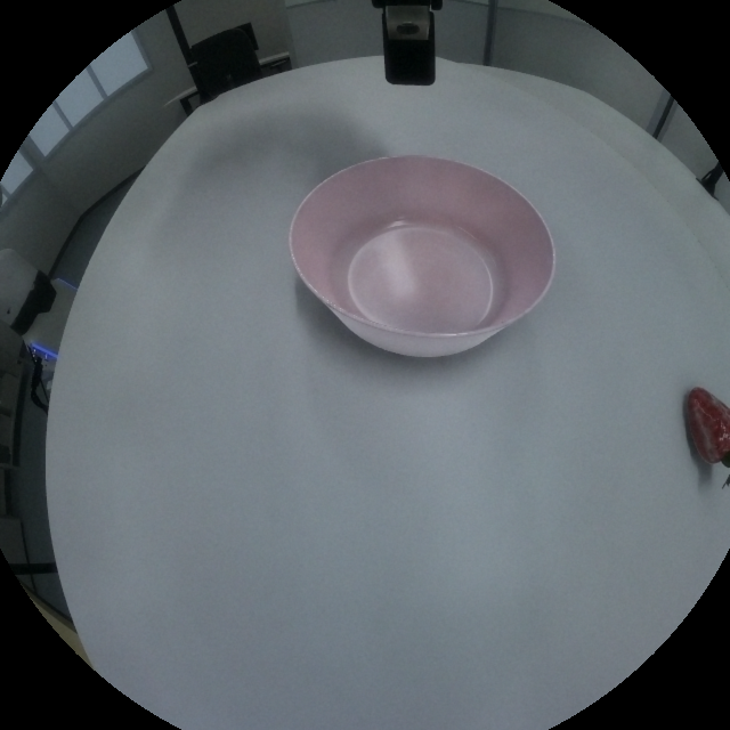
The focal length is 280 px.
Could you figure out which of the surface at (426,395) and the pink bowl at (384,243) is farther away?
the pink bowl at (384,243)
Estimate the true distance between the surface at (175,468) and the pink bowl at (384,243). (in cm)
18 centimeters
If I'm looking through this camera, how far away is the surface at (282,665), in cm?
8 centimeters
what is distance of the surface at (177,569) to the camera
(in cm)
10 centimeters
The surface at (229,412) is how far from the camera, in cm?
13 centimeters
